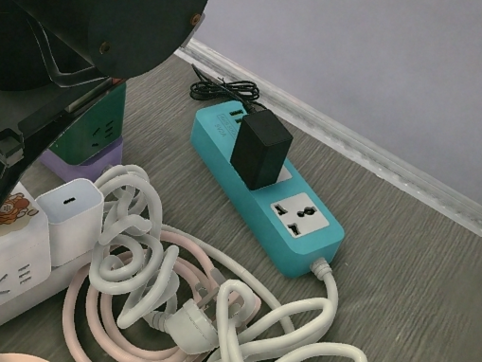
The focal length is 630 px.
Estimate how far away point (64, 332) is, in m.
0.403
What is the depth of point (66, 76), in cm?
24.1
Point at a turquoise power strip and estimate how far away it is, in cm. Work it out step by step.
Pixel: (312, 244)
Edges: (238, 212), (294, 167)
Span in the image = √((294 - 238)² + (212 - 167)²) = 72 px
Physical span ≈ 5.7 cm
Distance from the camera = focal length × physical span / span in the image = 630 × 5.7 / 72 = 49.9 cm
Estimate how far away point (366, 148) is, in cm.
60.3
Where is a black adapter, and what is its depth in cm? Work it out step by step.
Pixel: (257, 134)
Edges: (252, 190), (270, 109)
Span in the image = √((270 - 252)² + (190 - 109)²) = 83 px
Physical span ≈ 6.3 cm
Distance from the camera = focal length × physical span / span in the image = 630 × 6.3 / 83 = 47.8 cm
